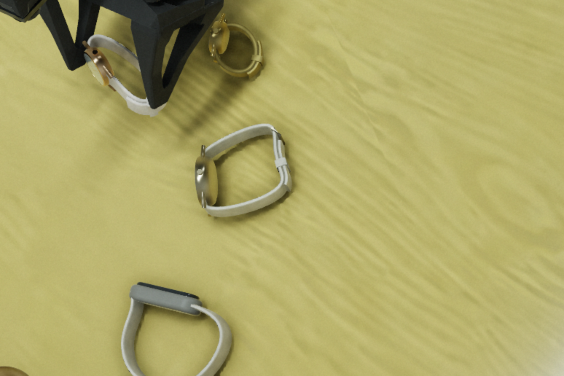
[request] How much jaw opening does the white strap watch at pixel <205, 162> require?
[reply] approximately 2.3 inches
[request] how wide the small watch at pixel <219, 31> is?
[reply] approximately 1.6 inches
